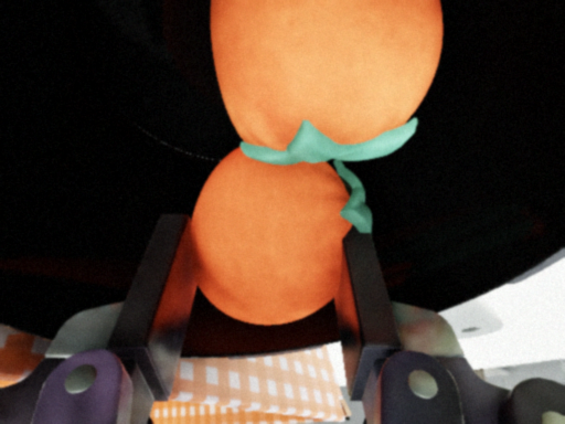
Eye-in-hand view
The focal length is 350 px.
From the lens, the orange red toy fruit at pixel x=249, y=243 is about 3.0 in away.
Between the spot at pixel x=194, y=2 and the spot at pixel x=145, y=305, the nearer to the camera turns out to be the spot at pixel x=145, y=305.
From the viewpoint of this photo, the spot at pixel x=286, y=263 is 3.0 in away.
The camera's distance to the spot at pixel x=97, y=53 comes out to 4.1 in.
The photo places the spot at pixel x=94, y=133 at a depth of 4.2 in.
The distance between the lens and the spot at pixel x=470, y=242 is 3.6 in.
